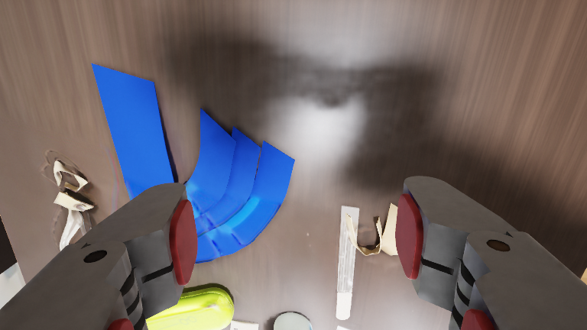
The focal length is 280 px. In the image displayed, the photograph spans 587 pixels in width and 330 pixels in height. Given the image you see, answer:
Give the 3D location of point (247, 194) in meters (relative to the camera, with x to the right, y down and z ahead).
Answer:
(-0.059, 0.037, 0.363)

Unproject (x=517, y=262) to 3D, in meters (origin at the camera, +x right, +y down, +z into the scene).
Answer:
(0.061, 0.026, 0.077)

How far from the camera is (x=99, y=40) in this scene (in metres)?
0.311

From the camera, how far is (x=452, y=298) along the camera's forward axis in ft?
0.339

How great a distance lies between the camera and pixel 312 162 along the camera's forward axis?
0.356 m

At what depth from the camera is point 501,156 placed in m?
0.349

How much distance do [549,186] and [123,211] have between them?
464mm

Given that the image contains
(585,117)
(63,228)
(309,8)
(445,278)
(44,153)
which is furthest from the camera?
(63,228)

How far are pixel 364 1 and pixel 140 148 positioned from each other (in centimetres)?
29.7

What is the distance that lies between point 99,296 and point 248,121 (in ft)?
0.926

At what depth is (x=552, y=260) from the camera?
0.254ft

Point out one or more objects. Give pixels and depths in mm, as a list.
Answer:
- nail file (342, 286): 419 mm
- tan strip (390, 224): 377 mm

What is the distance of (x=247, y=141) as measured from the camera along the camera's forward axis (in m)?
0.344

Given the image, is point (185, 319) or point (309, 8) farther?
point (185, 319)

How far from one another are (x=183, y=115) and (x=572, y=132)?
46.2 centimetres

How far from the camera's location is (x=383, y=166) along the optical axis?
356mm

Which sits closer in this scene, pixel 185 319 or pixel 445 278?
pixel 445 278

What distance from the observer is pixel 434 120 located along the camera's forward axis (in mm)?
335
